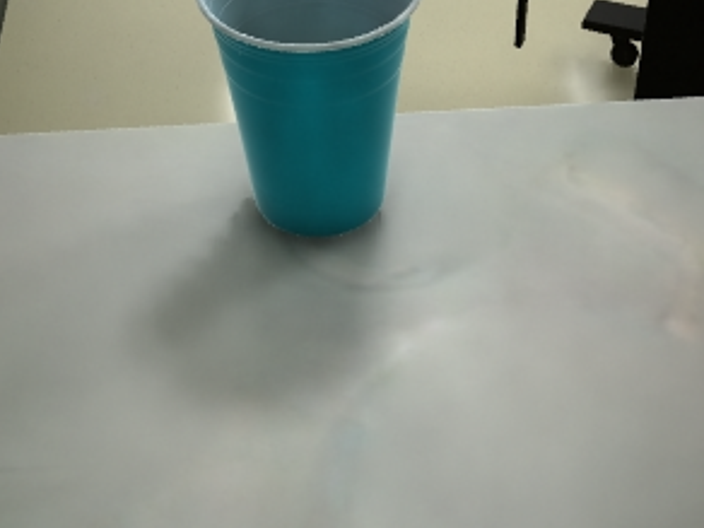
Depth difference? point x=437, y=153 vs. the blue cup seen at x=317, y=51.
=> about 133 mm
Depth difference? point x=194, y=131 vs. point x=608, y=321.
=> about 102 mm
Depth difference? point x=203, y=157 vs. point x=92, y=447.
=> about 131 mm
How far does the camera sit from point x=343, y=389?
=> about 576 mm
